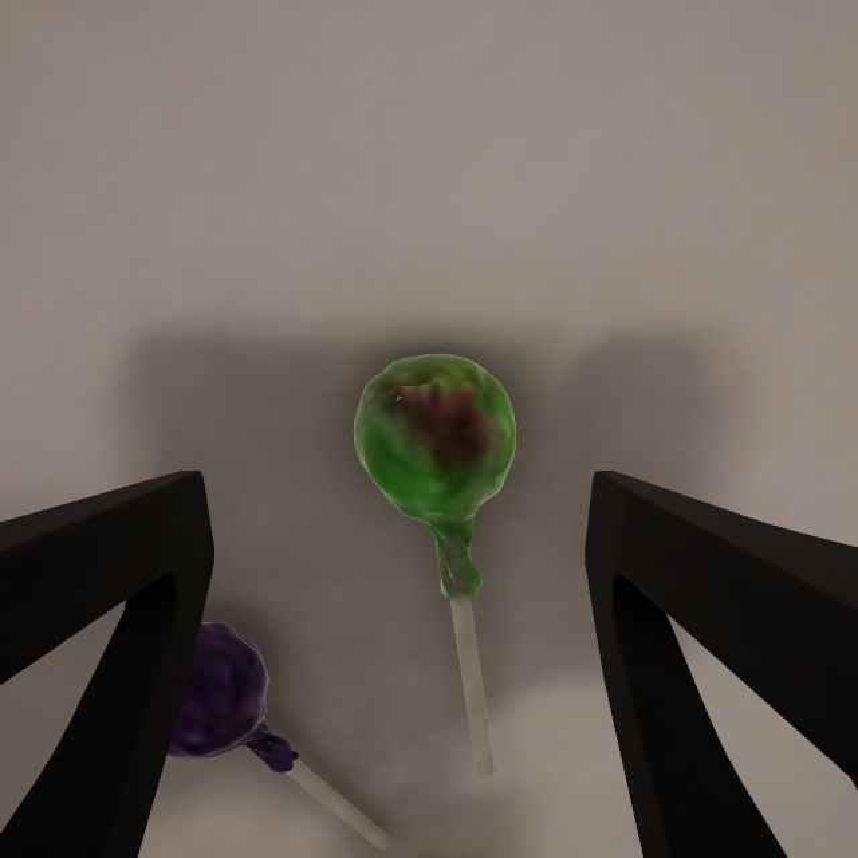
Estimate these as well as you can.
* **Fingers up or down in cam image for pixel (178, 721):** down
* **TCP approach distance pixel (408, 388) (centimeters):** 2
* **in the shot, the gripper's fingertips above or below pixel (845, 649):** above
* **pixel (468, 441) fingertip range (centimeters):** 2
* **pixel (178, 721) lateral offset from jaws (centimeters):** left 4
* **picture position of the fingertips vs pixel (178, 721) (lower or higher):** higher
